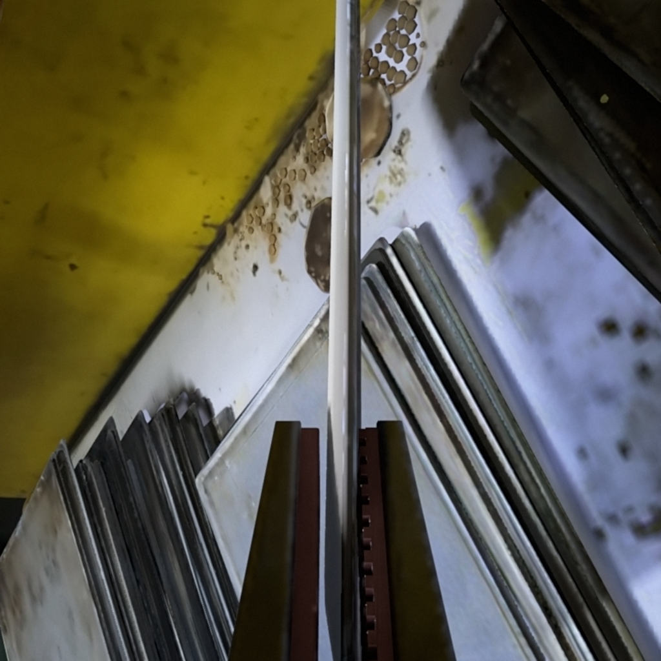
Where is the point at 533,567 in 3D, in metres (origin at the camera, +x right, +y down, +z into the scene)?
(0.131, 0.153, 0.495)

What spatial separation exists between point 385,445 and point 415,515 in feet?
0.048

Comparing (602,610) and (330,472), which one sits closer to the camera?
(330,472)

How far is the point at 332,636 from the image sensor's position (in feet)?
0.352

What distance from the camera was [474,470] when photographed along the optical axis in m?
0.535

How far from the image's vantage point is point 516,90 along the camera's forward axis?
50.5 centimetres

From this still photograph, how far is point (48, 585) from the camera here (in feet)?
2.881

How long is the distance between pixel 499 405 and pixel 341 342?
0.446 m

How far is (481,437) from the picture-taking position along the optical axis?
21.53 inches

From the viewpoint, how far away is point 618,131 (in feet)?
1.356

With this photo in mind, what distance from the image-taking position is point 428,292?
60.7cm

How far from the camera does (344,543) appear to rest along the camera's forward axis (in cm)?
10.7

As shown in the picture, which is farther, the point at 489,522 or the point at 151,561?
the point at 151,561

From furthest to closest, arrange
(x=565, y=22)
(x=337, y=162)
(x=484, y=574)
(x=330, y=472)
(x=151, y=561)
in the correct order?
(x=151, y=561) > (x=484, y=574) > (x=565, y=22) > (x=337, y=162) > (x=330, y=472)

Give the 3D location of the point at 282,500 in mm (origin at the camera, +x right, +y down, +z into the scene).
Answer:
(-7, 25, 111)

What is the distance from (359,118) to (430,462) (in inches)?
10.18

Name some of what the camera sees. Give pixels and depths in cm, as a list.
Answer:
- baking tray (345, 251): 13.1 cm

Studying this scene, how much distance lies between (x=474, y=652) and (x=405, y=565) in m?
0.475
